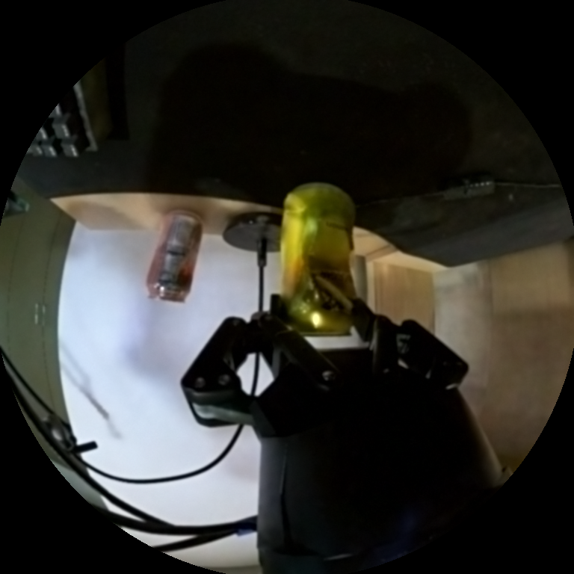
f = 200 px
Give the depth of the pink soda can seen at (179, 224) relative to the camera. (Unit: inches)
~8.8 inches
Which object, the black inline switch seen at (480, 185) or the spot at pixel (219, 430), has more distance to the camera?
the spot at pixel (219, 430)
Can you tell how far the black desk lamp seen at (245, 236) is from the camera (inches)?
~11.2 inches
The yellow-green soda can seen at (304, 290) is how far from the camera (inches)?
~5.1 inches
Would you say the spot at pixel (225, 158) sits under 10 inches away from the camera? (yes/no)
yes
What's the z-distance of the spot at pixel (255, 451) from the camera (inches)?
~22.9 inches
